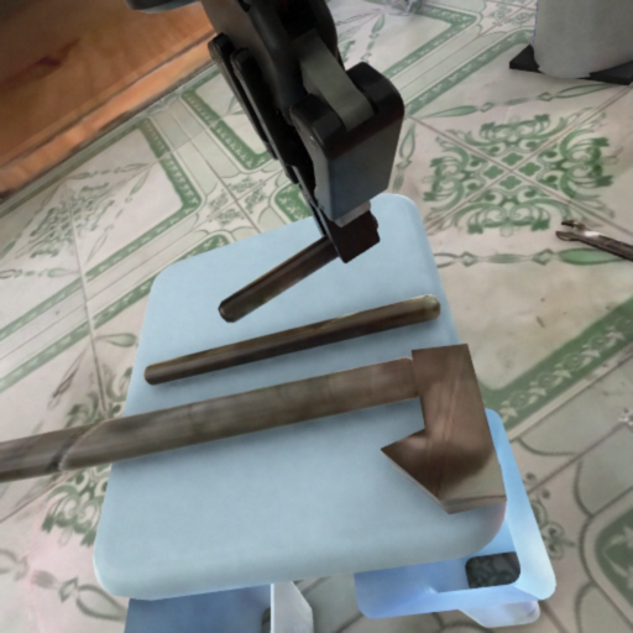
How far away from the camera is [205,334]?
12.57 inches

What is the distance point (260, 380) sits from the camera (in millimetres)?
279

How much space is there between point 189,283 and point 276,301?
0.087 meters

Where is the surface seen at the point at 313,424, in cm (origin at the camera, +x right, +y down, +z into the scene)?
(-0.2, 5.9, 24.8)

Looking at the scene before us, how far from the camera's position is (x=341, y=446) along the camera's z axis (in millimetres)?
235

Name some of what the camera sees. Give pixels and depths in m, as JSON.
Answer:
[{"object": "wrench", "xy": [597, 240], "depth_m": 0.451}, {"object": "slender metal rod", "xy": [268, 348], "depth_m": 0.274}, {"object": "short dark rod", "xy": [267, 288], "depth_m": 0.223}]

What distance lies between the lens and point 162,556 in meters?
0.235

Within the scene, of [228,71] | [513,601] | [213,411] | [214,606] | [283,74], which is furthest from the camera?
[214,606]

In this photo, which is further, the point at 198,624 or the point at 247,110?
the point at 198,624

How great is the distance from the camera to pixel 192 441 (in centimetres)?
25.2

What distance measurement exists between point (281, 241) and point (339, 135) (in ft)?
0.740

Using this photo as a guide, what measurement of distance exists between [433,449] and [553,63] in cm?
63.9

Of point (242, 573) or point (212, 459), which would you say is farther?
point (212, 459)

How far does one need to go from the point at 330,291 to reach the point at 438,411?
12.4cm

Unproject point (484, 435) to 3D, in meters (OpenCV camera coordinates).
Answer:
(0.069, 0.049, 0.187)

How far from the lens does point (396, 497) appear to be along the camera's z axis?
8.31 inches

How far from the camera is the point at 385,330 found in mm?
261

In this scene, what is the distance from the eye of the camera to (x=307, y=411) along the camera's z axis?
23.2cm
